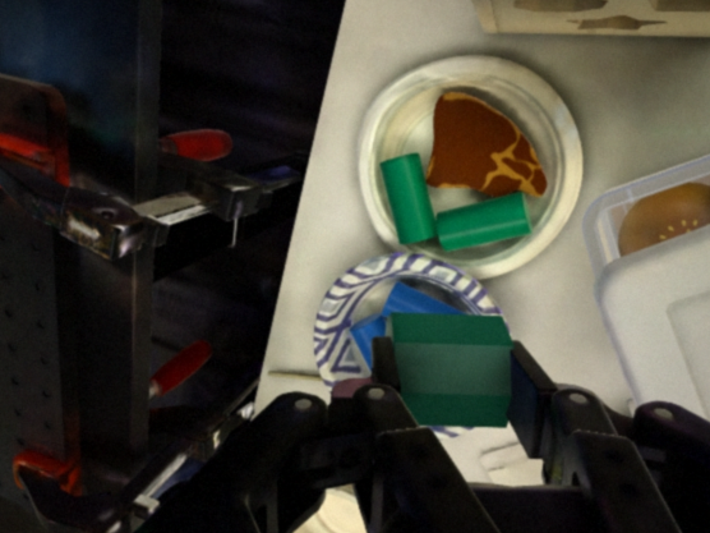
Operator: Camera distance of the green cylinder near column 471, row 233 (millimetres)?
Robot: ~322 millimeters.
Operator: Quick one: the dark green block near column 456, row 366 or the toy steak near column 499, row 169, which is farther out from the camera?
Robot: The toy steak.
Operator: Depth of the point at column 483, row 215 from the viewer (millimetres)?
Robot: ~317 millimeters.
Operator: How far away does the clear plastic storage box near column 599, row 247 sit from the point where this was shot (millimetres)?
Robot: ~220 millimeters.
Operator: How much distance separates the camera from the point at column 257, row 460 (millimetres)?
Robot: ~95 millimeters.
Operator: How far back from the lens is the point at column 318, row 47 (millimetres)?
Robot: ~1079 millimeters.
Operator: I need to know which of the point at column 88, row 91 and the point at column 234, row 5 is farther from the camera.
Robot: The point at column 234, row 5.
